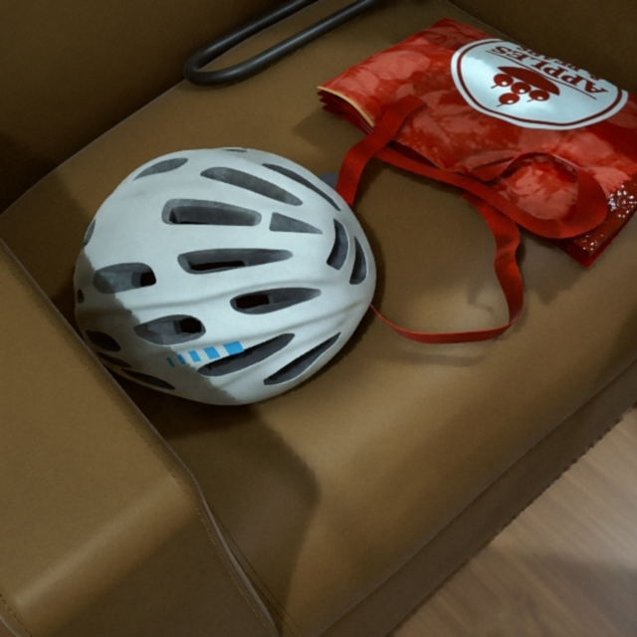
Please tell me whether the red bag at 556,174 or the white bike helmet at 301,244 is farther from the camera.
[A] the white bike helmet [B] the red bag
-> B
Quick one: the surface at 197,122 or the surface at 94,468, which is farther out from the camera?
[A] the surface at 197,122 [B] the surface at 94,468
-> A
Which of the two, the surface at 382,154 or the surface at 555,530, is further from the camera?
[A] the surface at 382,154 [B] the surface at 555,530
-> B
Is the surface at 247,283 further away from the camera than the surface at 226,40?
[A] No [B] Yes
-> A
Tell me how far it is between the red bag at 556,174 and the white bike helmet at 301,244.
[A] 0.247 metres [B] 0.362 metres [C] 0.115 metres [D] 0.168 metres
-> A
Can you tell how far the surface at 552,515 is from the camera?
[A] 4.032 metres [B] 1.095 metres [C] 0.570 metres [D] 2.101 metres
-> B
